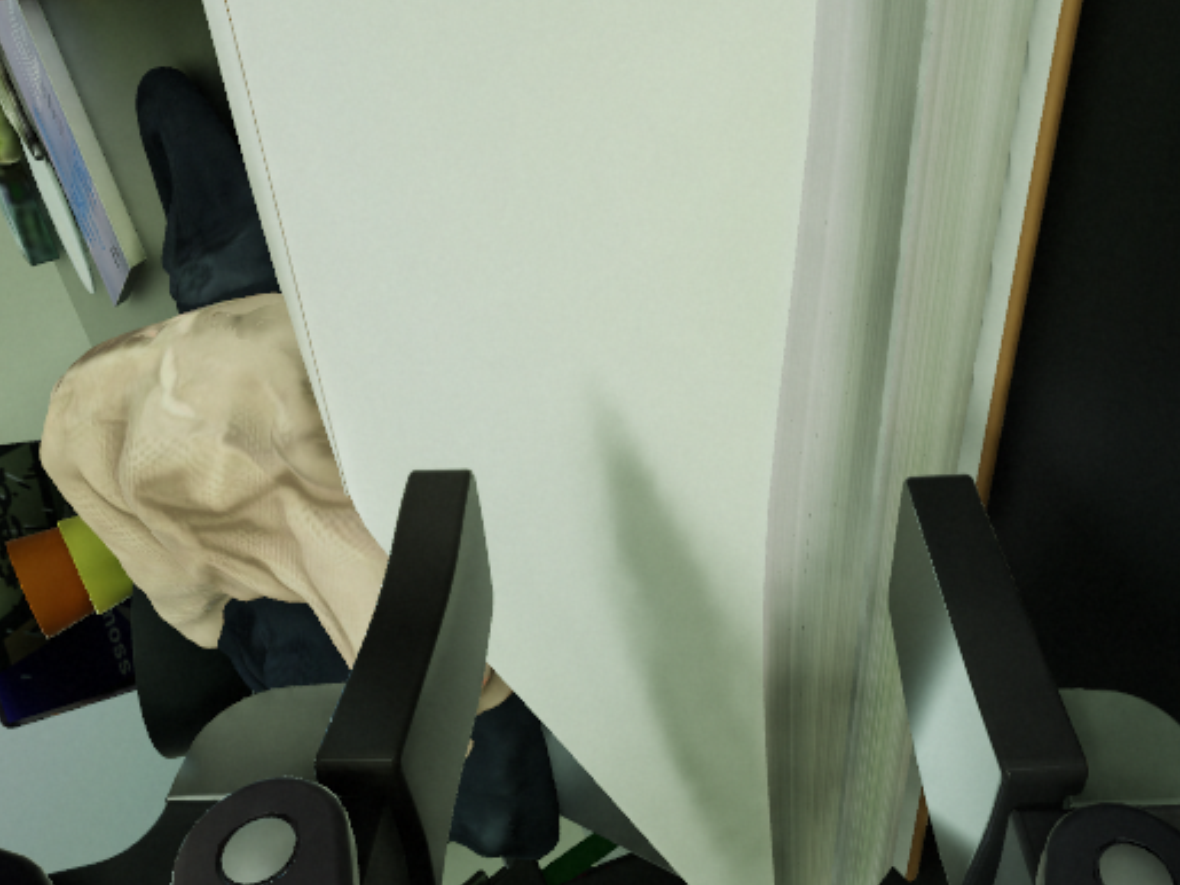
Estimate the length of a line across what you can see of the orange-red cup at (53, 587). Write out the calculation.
True size ≈ 7.3 cm
Edge pixels: (29, 534), (70, 625)
Size in the image = √((70 − 29)² + (625 − 534)²) = 100 px
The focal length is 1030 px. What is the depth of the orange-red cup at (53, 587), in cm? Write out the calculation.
Depth = focal length × true size / size in the image = 1030 × 7.3 / 100 = 75.2 cm
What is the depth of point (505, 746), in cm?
35.6
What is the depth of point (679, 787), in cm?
17.7
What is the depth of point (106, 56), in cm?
58.3
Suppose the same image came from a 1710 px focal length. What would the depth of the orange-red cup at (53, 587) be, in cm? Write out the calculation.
Depth = focal length × true size / size in the image = 1710 × 7.3 / 100 = 124.8 cm
